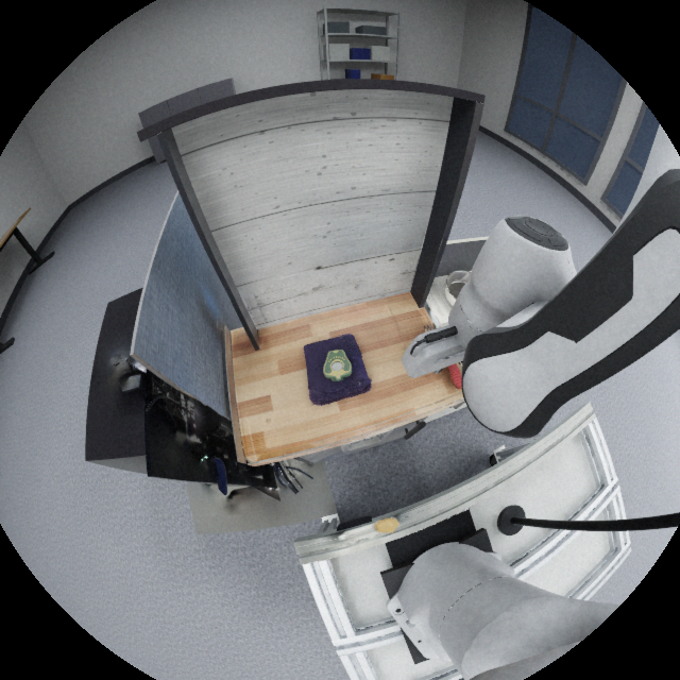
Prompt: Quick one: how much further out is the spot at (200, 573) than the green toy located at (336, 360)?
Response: about 17.0 centimetres

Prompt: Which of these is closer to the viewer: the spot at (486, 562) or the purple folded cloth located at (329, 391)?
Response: the spot at (486, 562)

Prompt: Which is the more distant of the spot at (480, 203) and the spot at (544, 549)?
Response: the spot at (480, 203)

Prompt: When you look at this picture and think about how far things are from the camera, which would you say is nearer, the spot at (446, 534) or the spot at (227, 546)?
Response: the spot at (446, 534)

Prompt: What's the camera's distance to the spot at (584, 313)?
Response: about 10.0 centimetres

